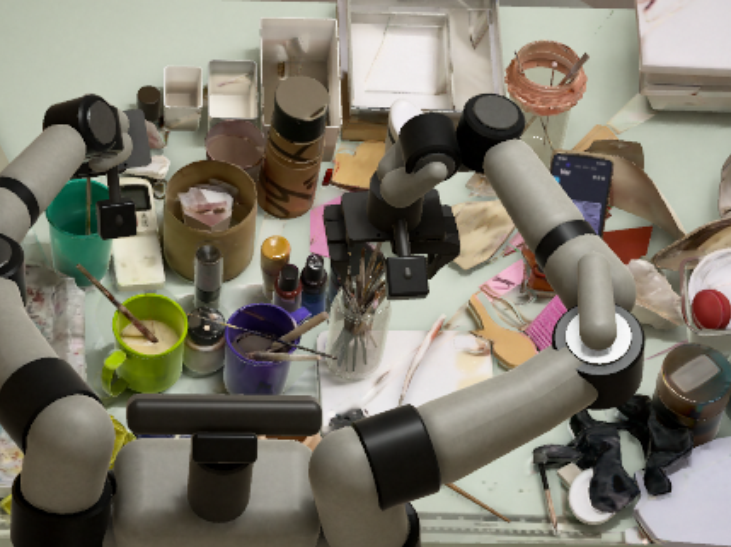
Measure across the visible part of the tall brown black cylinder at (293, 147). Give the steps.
Physical size: about 6.9 cm
Opposite edges: (267, 142), (323, 153)
Size in pixels = sqrt((323 - 267)^2 + (153 - 142)^2) = 57 px
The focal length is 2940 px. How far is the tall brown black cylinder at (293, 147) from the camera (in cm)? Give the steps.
Distance = focal length * physical size / size in pixels = 2940 * 6.9 / 57 = 355.9 cm
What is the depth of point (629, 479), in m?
3.406
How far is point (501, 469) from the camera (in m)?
3.438
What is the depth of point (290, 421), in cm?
268.7
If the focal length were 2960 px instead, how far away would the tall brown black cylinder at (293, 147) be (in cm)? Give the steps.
Distance = focal length * physical size / size in pixels = 2960 * 6.9 / 57 = 358.3 cm
